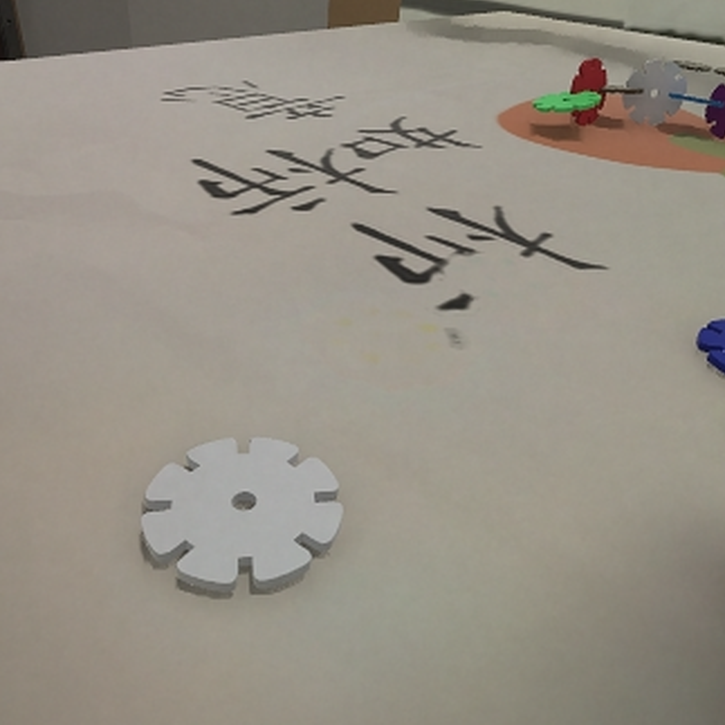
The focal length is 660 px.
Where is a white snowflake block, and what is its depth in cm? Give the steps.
Pixel: (270, 474)
Opposite edges: (143, 515), (343, 515)
Apparent size = 343 - 143 = 200 px
Real size ≈ 3.2 cm
Depth = focal length · real size / apparent size = 660 · 3.2 / 200 = 10.6 cm
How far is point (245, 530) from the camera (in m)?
0.105
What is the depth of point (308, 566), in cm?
10.2
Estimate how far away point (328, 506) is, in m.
0.111
